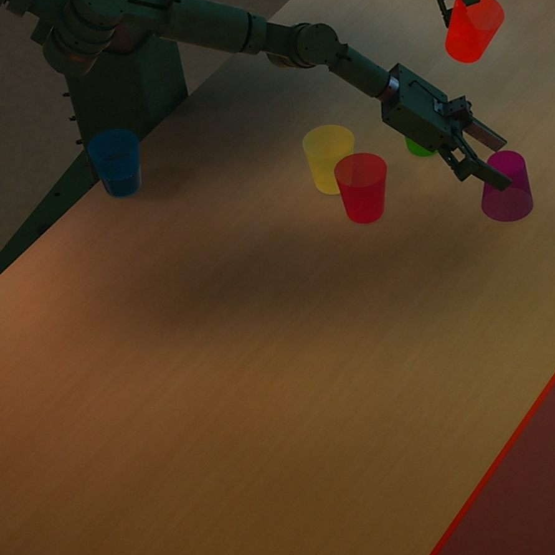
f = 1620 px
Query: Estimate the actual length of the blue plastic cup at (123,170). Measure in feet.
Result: 0.3
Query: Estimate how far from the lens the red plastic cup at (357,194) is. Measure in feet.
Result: 7.7
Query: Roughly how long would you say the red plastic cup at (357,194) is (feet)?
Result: 0.3
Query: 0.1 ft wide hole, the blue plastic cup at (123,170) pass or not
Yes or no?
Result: no
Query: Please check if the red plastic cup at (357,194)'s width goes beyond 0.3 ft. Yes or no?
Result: no
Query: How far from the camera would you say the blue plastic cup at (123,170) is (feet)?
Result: 8.0
